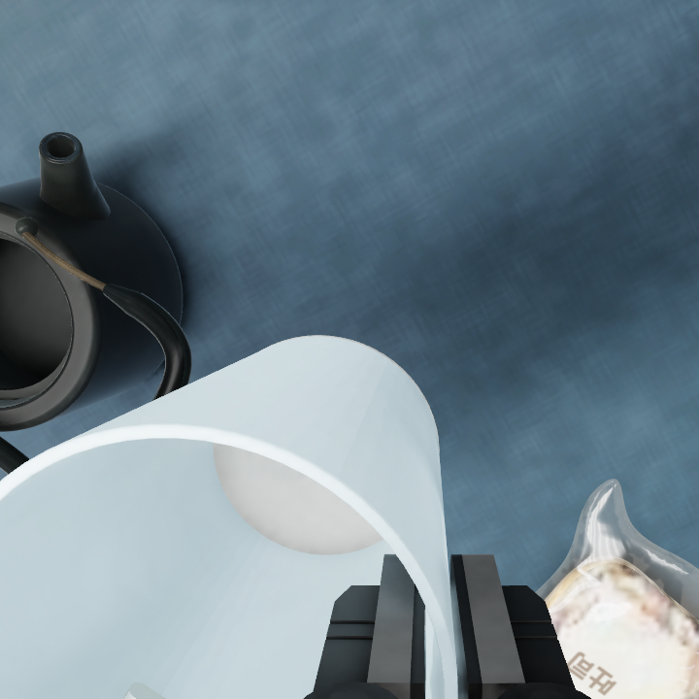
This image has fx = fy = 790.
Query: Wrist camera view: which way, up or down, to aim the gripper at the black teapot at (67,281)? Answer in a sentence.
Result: In image space, the end effector points at the black teapot at (67,281) after moving up.
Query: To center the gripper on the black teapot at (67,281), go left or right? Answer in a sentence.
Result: In this image, the black teapot at (67,281) sits on the gripper's left.
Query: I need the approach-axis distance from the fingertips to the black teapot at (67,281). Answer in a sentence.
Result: Depth-wise, along the approach, the black teapot at (67,281) lies in front of the fingers by 14.3 centimetres.
